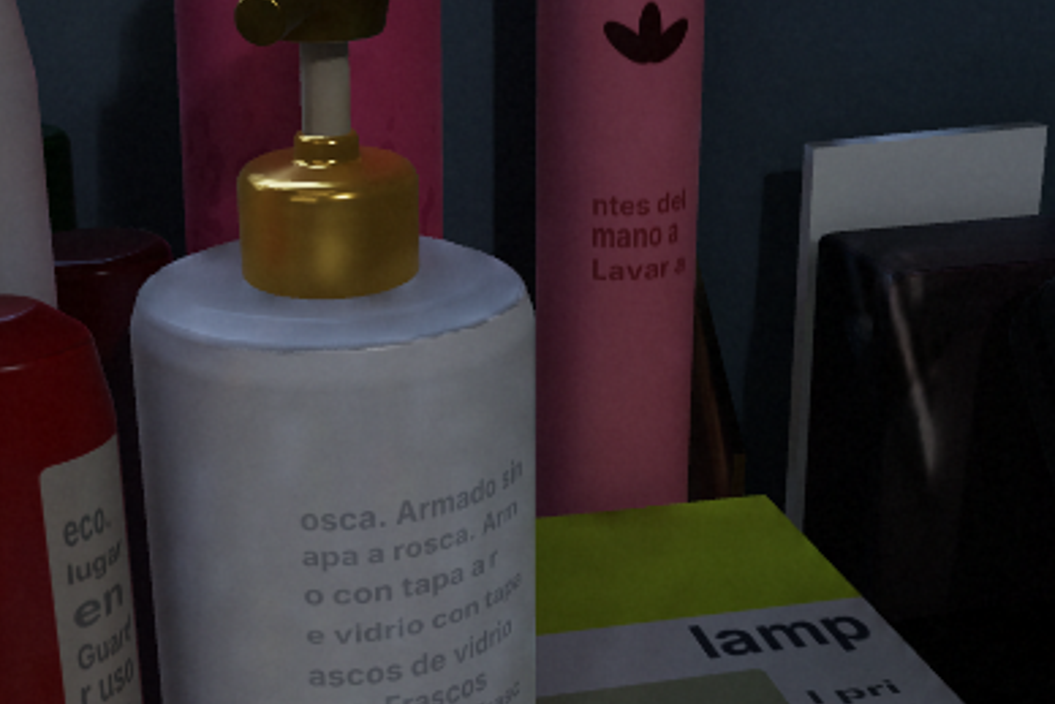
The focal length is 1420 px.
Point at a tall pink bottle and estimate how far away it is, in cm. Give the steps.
Pixel: (610, 265)
Edges: (538, 7), (703, 11)
Size in the image = sqrt((703 - 538)**2 + (11 - 7)**2) = 165 px
True size ~ 4.8 cm
Distance from the camera = focal length * true size / size in the image = 1420 * 4.8 / 165 = 41.3 cm
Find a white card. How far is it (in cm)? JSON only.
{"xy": [972, 188], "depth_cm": 47.6}
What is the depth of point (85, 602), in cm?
24.7
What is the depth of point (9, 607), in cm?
24.1
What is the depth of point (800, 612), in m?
0.37
